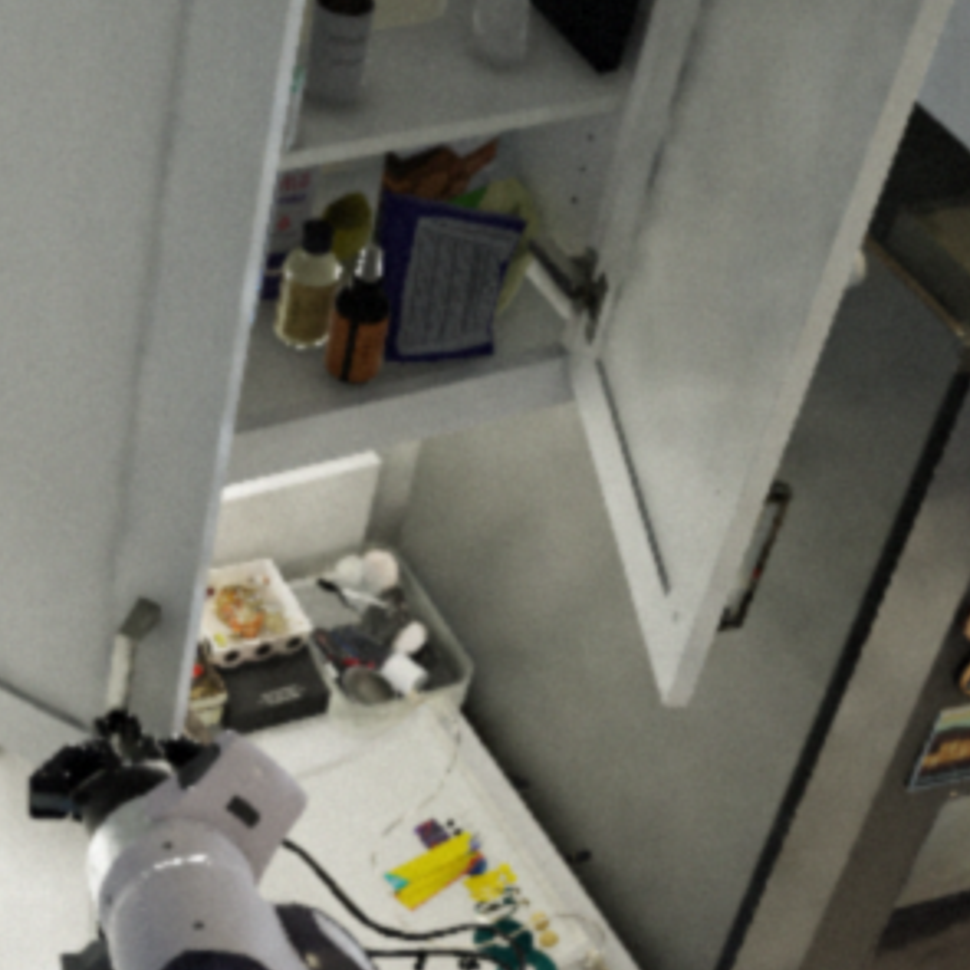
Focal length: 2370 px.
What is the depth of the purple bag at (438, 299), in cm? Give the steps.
Physical size: about 13.8 cm
Opposite edges: (428, 361), (454, 204)
Size in the image = sqrt((454 - 428)^2 + (361 - 204)^2) = 159 px
Depth = focal length * physical size / size in the image = 2370 * 13.8 / 159 = 205.7 cm
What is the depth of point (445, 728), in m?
2.42
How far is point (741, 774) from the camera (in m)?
2.03
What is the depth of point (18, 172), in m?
1.34
